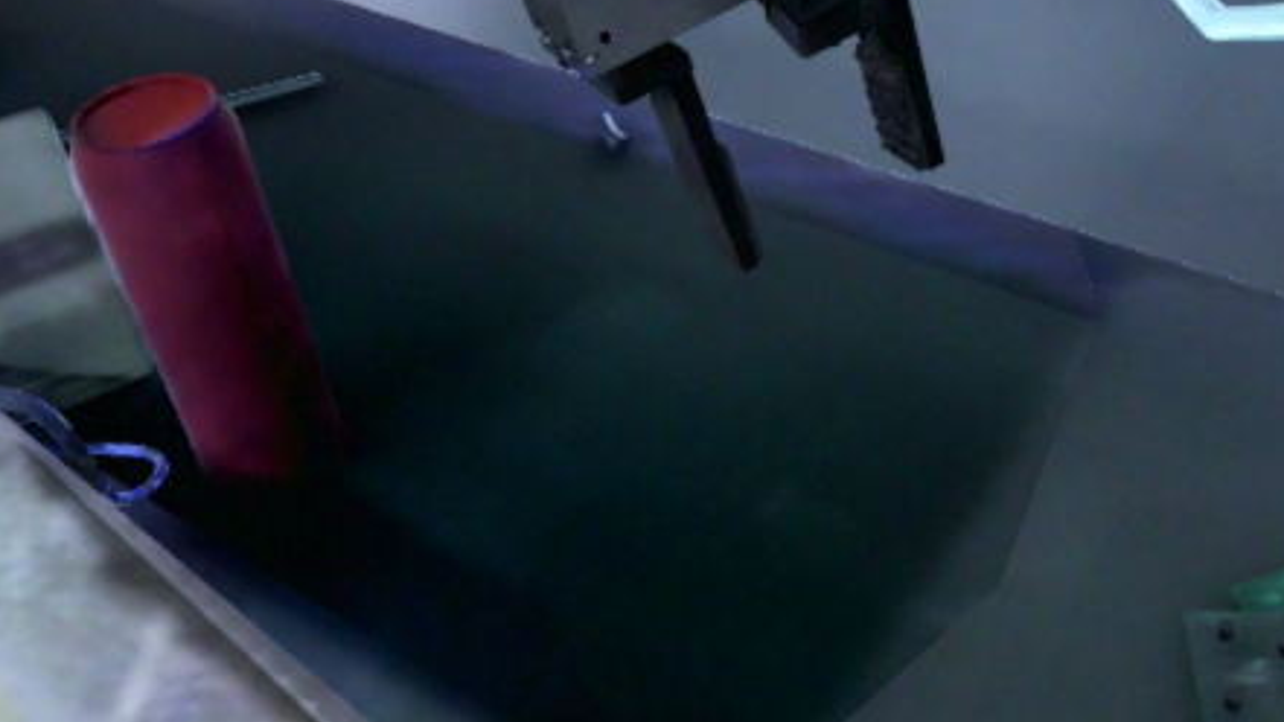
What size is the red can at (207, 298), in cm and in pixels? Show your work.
True span ≈ 16.2 cm
Edge pixels: (132, 79), (272, 488)
Span in the image = √((272 - 132)² + (488 - 79)²) = 432 px
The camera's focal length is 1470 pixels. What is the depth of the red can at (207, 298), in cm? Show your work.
Depth = focal length · true span / span in the image = 1470 · 16.2 / 432 = 55.1 cm
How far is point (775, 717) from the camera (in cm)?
47.6
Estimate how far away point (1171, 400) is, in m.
0.568
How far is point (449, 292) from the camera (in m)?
0.664
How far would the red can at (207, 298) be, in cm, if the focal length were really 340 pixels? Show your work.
Depth = focal length · true span / span in the image = 340 · 16.2 / 432 = 12.8 cm
